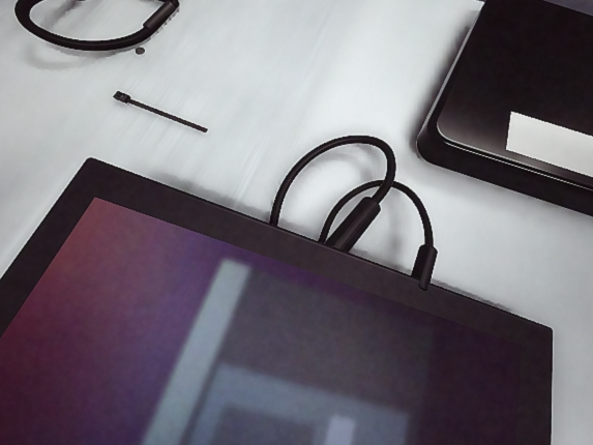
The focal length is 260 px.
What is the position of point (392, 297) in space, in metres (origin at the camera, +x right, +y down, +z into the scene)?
(0.034, 0.025, 0.087)

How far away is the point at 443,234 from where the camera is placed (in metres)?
0.122

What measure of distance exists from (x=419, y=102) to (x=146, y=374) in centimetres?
17.0

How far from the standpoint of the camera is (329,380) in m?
0.080

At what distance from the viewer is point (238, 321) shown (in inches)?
3.16

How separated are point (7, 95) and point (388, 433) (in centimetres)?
24.3

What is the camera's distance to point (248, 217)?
0.283 ft

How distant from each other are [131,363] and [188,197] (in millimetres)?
45

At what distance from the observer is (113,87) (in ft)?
0.524

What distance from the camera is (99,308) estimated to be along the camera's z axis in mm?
77

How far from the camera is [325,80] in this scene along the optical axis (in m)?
0.150

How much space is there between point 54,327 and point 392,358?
9.2 centimetres

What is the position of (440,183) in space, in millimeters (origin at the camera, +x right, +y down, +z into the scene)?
(78, -21, 128)

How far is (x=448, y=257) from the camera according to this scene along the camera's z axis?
0.390ft

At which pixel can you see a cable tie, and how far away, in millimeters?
(126, 96), 153 millimeters

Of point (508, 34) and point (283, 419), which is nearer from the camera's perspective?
point (283, 419)

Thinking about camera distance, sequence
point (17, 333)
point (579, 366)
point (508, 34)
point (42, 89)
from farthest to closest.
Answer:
point (42, 89), point (508, 34), point (579, 366), point (17, 333)

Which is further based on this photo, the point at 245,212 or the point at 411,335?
the point at 245,212
